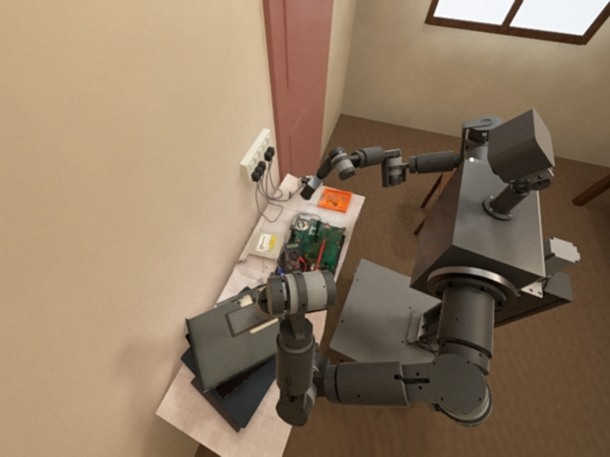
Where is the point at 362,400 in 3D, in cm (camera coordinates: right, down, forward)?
(10.3, 30.8, 45.2)

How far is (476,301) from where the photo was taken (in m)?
0.50

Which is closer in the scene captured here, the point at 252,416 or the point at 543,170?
the point at 543,170

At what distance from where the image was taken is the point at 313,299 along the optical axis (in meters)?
0.38

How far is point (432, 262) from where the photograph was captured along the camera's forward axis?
601 mm

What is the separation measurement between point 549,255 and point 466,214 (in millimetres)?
230

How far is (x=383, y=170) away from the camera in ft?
3.28

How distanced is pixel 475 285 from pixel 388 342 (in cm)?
88.3

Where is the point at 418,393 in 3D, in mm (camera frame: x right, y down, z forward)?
(193, 280, 428)

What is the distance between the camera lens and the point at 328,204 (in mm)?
1206

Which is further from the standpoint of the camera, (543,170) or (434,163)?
(434,163)

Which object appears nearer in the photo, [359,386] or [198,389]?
[359,386]

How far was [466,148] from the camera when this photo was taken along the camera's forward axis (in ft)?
2.81

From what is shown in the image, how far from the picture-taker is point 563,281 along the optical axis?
2.202 ft

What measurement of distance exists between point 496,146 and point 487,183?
0.643 feet

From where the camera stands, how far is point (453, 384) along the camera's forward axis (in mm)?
414

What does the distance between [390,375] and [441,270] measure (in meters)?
0.25
